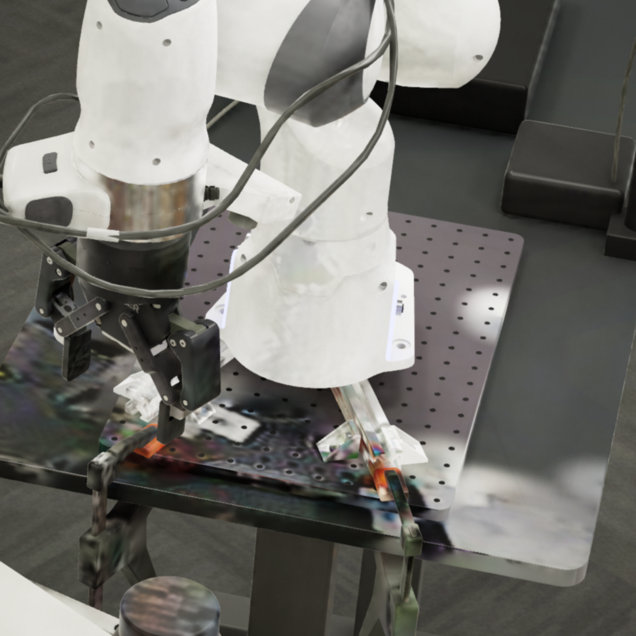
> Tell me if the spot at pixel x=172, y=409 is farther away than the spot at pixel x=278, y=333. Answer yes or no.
no
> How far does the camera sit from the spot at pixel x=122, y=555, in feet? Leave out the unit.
7.6
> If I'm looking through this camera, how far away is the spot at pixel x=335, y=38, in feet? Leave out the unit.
5.6
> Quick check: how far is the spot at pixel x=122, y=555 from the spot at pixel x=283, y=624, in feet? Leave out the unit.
0.9
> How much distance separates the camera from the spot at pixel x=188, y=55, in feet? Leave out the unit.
5.5
